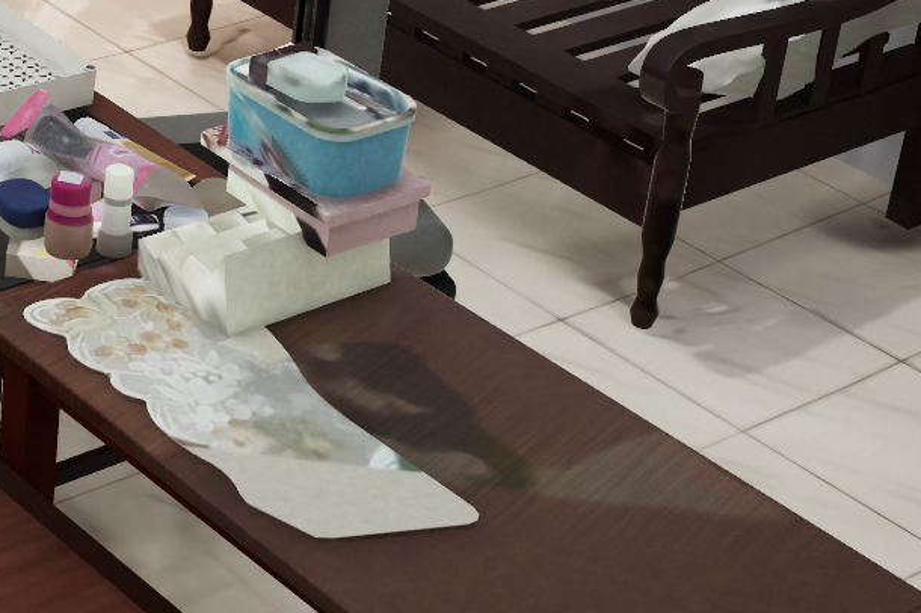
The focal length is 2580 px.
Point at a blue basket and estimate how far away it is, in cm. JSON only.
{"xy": [314, 115], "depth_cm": 306.1}
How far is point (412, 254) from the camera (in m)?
3.88
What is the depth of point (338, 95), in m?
3.06
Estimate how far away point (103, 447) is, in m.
3.40
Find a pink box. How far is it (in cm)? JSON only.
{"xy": [289, 207], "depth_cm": 307.8}
